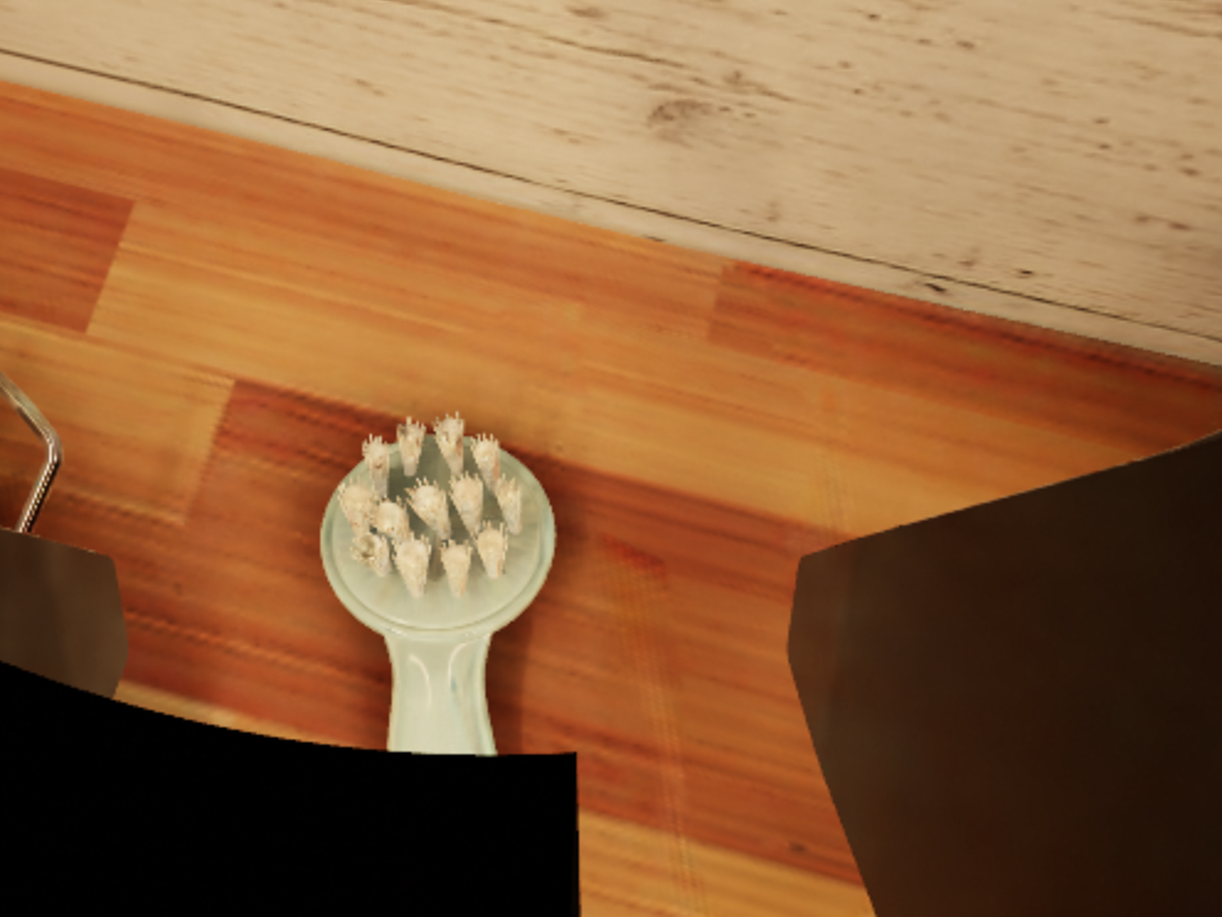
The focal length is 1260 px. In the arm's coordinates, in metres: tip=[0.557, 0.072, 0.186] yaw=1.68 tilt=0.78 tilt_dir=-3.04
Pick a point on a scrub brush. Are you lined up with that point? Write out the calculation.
Scrub brush: at (457, 526)
Where the gripper would land if it went straight down: (468, 651)
Offset right in the picture ≈ -0.003 m
Offset up in the picture ≈ 0.021 m
Picture right, in the arm's axes = (cos(yaw), sin(yaw)) = (cos(1.68), sin(1.68)) = (-0.109, 0.994)
Picture up, in the arm's axes = (-sin(yaw), cos(yaw)) = (-0.994, -0.109)
Move = offset right × picture right + offset up × picture up = -0.003 × (-0.109, 0.994) + 0.021 × (-0.994, -0.109) = (-0.021, -0.005) m
Goal = tip + move = (0.557, 0.072) + (-0.021, -0.005) = (0.536, 0.067) m
Distance to move = √((-0.021)² + (-0.005)²) = 0.022 m
Lined up (within 0.02 m)? 0.022 ≥ 0.02, so no
